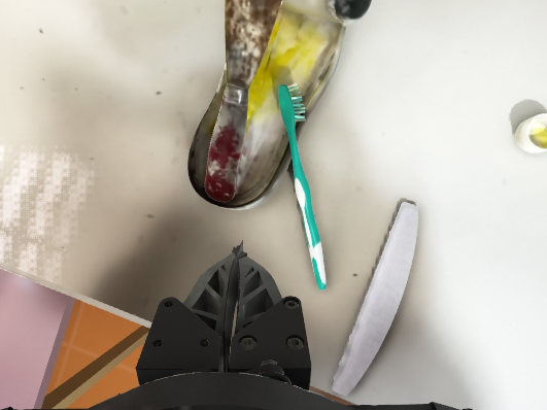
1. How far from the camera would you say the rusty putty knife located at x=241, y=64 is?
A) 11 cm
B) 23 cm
B
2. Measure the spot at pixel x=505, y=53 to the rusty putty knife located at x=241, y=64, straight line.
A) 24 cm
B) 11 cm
A
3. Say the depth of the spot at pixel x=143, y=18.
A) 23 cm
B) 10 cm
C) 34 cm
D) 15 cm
C
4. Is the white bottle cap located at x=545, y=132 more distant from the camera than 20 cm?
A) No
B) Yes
B
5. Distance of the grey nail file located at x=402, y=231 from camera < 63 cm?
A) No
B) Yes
B
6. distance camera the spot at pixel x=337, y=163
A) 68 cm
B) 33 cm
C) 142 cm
B
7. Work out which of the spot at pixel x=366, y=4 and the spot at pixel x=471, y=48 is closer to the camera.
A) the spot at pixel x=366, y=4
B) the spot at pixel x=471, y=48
A
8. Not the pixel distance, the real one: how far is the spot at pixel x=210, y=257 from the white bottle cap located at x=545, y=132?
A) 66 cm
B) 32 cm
B
